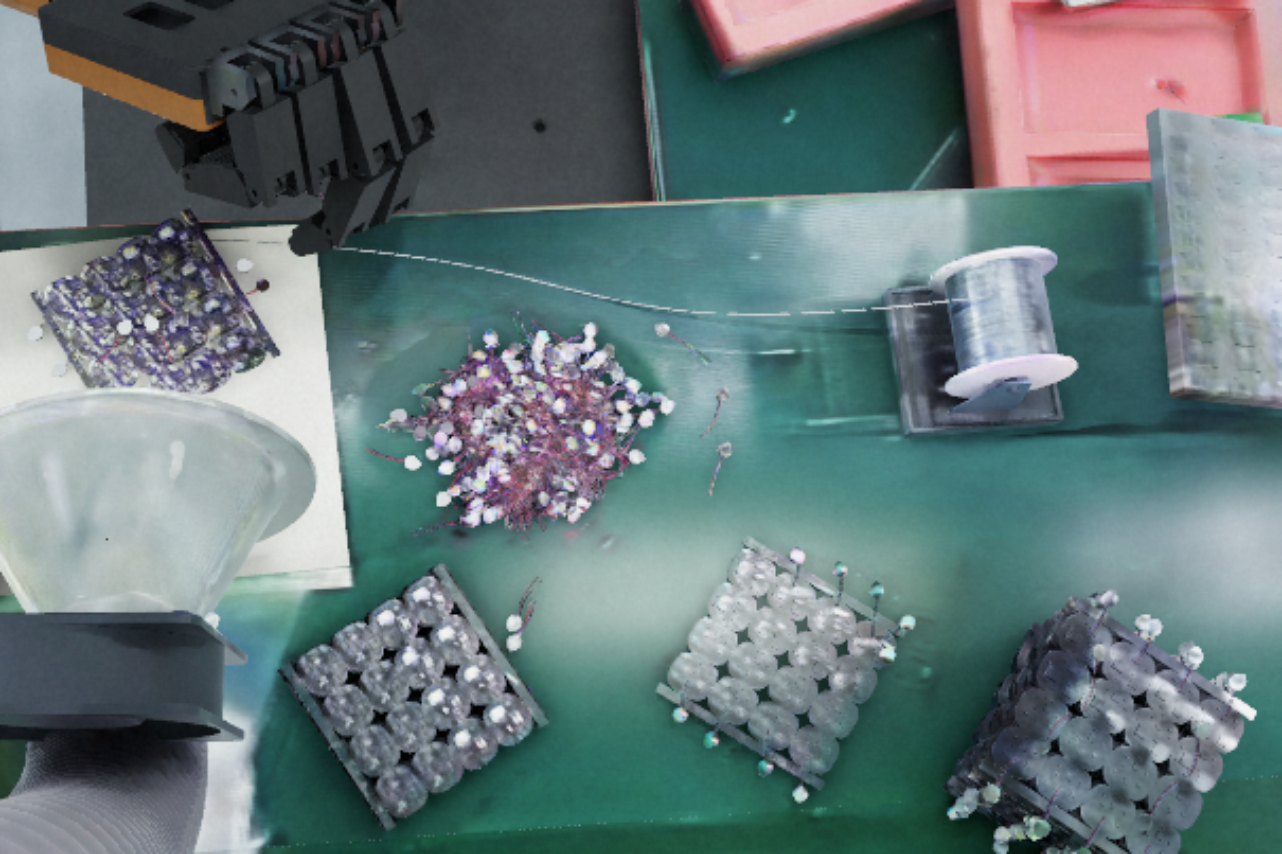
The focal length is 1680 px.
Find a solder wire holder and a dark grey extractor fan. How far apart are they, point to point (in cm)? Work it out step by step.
Solder wire holder: at (990, 380), depth ≈ 93.7 cm
Dark grey extractor fan: at (92, 672), depth ≈ 62.7 cm
Gap in the image plane ≈ 45.2 cm
Depth gap = 93.7 - 62.7 = 31.0 cm
Total distance = √(gap in the image plane² + depth gap²) = √(45.2² + 31.0²) = 54.8 cm
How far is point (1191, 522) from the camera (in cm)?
98.3
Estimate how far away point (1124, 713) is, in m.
0.85
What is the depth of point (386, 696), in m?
0.92
